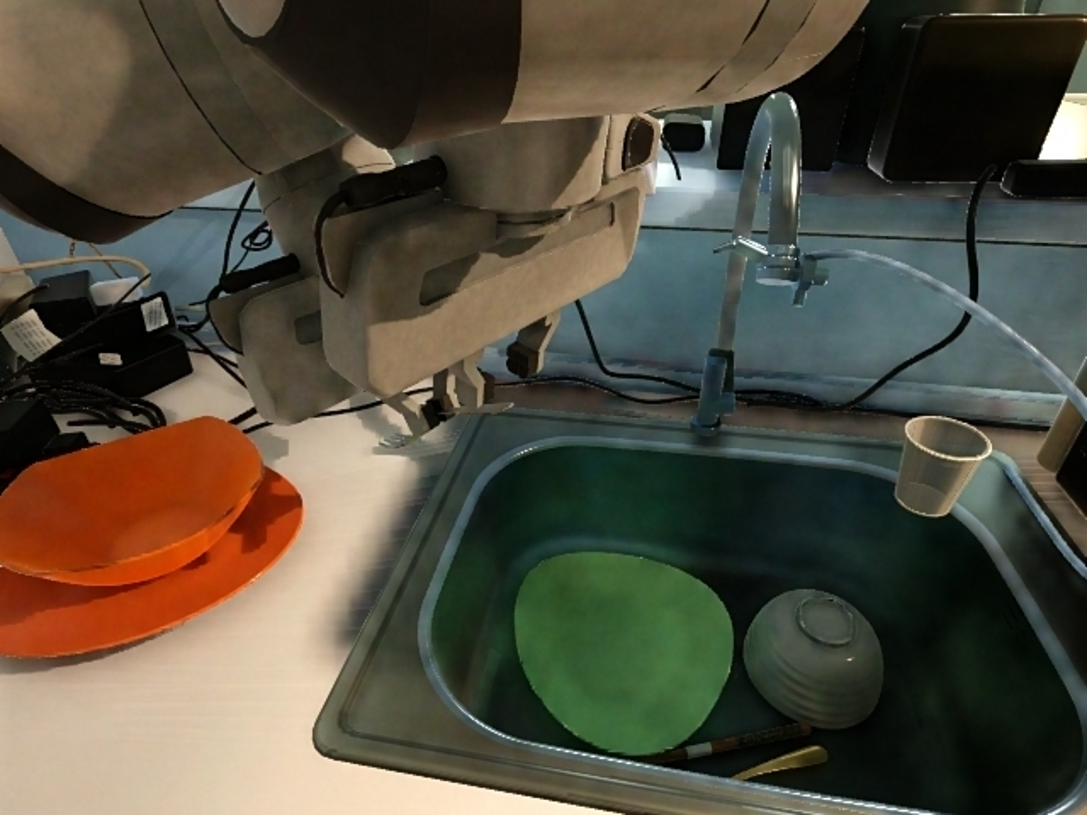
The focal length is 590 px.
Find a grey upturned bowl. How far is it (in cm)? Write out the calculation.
Location: (807, 661)
Opposite edges: (787, 716), (845, 601)
Span in pixels = √((845 - 787)² + (716 - 601)²) = 129 px
Real span ≈ 12.6 cm
Distance = focal length × real span / span in pixels = 590 × 12.6 / 129 = 57.6 cm
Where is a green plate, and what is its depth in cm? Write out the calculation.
Location: (608, 668)
Opposite edges: (514, 617), (723, 686)
Span in pixels = √((723 - 514)² + (686 - 617)²) = 220 px
Real span ≈ 22.1 cm
Distance = focal length × real span / span in pixels = 590 × 22.1 / 220 = 59.3 cm
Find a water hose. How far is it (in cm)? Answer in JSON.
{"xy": [861, 257], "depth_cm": 38.9}
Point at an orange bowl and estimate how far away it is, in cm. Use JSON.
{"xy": [172, 503], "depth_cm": 55.3}
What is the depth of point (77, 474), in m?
0.527
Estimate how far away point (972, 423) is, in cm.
66.7
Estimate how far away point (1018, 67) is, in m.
0.546
